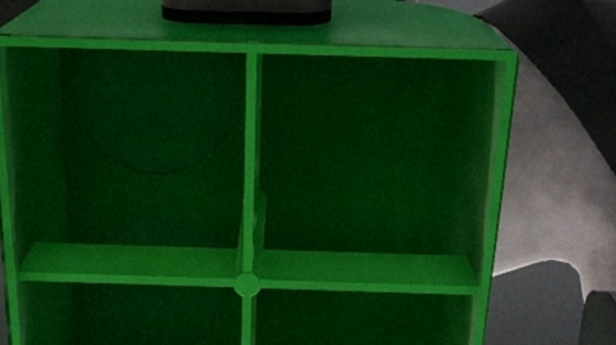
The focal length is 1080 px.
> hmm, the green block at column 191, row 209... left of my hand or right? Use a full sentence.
Relative to the end effector, the green block at column 191, row 209 falls on the left.
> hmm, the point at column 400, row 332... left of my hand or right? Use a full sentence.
Relative to the end effector, the point at column 400, row 332 falls on the right.
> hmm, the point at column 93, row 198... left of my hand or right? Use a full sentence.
Relative to the end effector, the point at column 93, row 198 falls on the left.
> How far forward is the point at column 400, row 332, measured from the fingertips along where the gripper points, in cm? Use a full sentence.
The fingertips would come level with the point at column 400, row 332 after a forward move of 2cm.
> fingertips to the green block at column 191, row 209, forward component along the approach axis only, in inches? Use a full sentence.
In the pointing direction, the distance still to close between the jaws and the green block at column 191, row 209 is 1in.
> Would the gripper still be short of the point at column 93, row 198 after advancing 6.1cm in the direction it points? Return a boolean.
False
